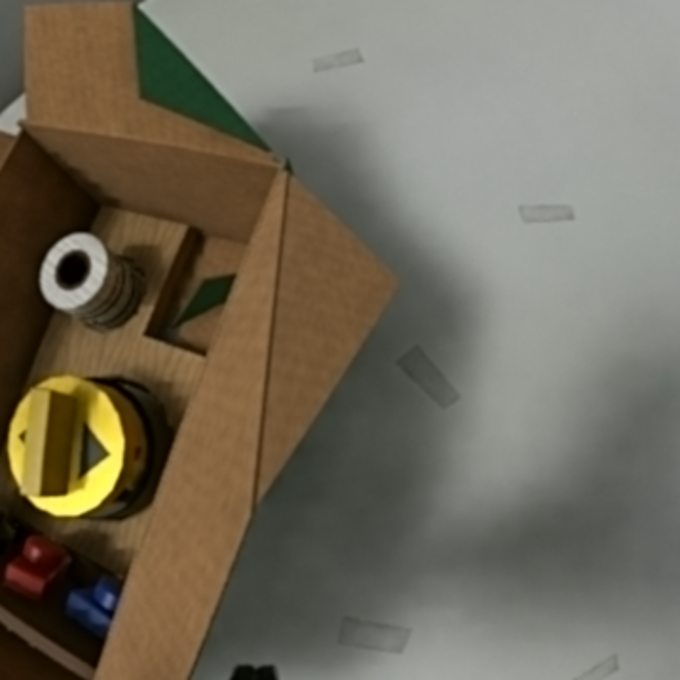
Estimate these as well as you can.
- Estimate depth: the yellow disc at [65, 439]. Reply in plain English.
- About 18.1cm from the camera.
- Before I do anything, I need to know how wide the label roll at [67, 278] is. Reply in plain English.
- About 3.1cm.
